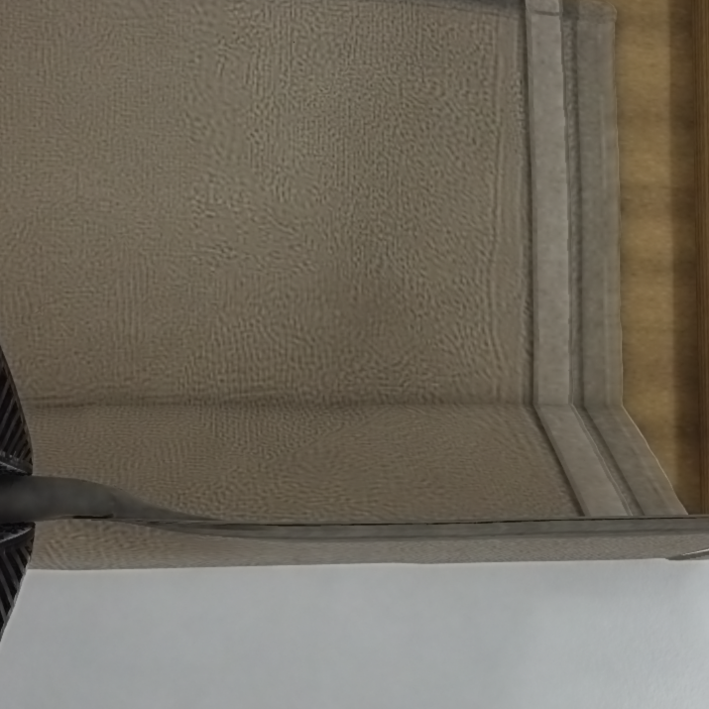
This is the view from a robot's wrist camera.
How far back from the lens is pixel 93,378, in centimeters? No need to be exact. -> 36 centimeters.
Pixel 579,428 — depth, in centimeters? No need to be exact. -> 37 centimeters.
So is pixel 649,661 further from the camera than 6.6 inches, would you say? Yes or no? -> Yes.
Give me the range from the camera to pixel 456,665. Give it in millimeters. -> 376 millimeters.
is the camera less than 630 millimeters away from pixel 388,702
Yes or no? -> Yes.
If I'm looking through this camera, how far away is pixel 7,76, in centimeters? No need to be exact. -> 37 centimeters.
